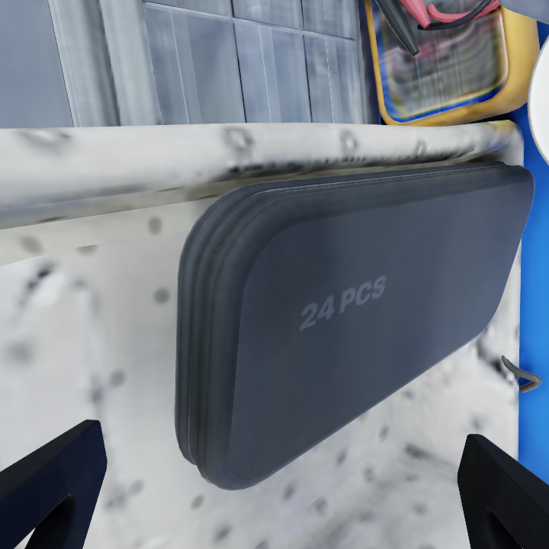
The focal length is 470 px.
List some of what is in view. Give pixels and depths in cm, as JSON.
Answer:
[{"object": "dark grey case", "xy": [259, 334], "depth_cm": 12.7}]

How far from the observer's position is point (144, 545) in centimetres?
21.0

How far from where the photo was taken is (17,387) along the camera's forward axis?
16.9 cm

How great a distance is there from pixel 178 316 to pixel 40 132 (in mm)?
56

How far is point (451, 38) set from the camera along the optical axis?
237 millimetres

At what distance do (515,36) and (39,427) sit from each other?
10.46 inches

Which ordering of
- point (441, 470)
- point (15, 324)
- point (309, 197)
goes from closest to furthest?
point (309, 197)
point (15, 324)
point (441, 470)

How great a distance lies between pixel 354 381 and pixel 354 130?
0.300ft

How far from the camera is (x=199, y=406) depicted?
13.1cm

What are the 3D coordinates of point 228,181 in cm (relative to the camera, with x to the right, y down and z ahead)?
(-1.3, -2.7, 13.5)

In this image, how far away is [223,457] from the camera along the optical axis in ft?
0.450

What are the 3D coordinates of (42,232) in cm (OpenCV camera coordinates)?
(-7.9, -1.4, 16.5)

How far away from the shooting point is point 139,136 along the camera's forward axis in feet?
0.361

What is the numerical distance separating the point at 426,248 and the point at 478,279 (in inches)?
2.69

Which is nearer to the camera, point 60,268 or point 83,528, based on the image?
point 83,528

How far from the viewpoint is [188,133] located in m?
0.118

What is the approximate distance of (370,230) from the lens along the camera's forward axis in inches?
5.74

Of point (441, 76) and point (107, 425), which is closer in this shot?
point (107, 425)
